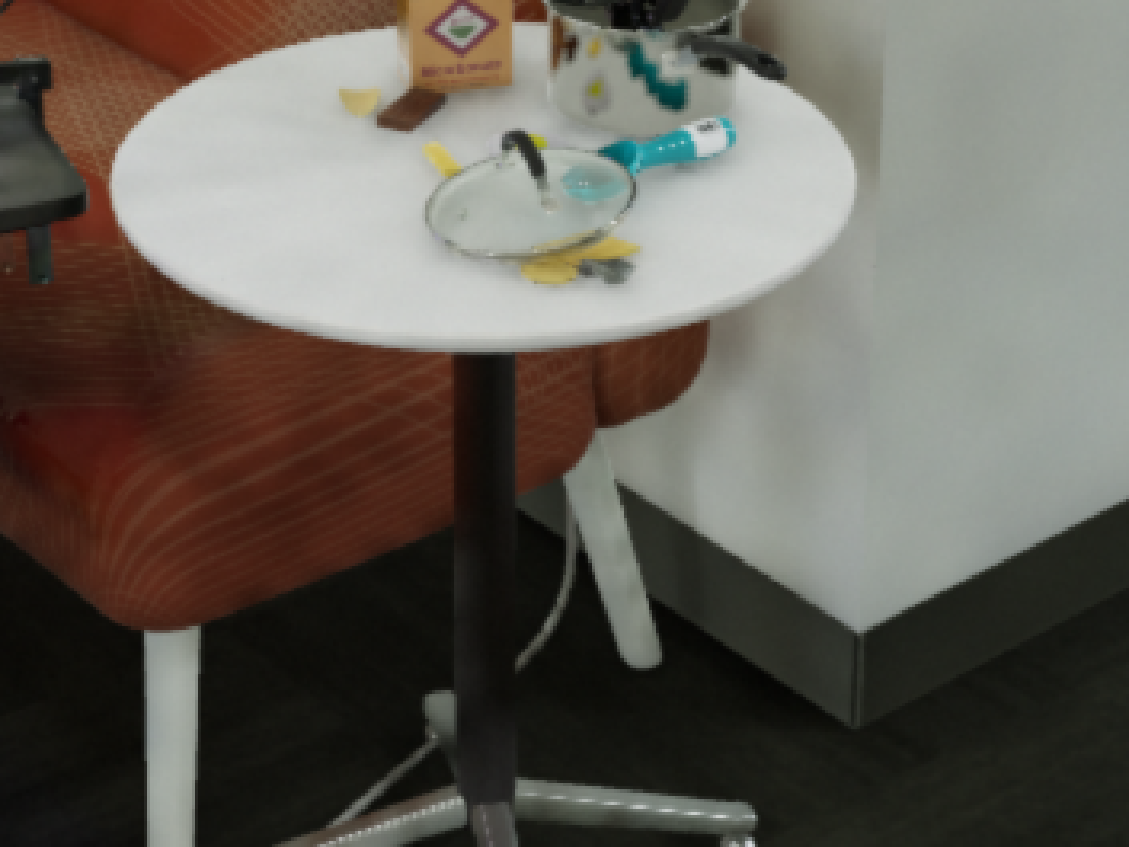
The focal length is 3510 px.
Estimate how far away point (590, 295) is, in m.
2.66
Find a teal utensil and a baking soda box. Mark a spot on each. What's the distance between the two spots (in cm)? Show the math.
Teal utensil: pixel (673, 151), depth ≈ 283.6 cm
Baking soda box: pixel (449, 23), depth ≈ 297.3 cm
Gap across the image ≈ 21.4 cm
Depth gap = 297.3 − 283.6 = 13.7 cm
Total distance = √(gap across the image² + depth gap²) = √(21.4² + 13.7²) = 25.4 cm
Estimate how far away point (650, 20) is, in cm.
290.3
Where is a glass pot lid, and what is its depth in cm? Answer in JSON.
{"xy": [481, 209], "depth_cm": 272.7}
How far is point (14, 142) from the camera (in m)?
2.85
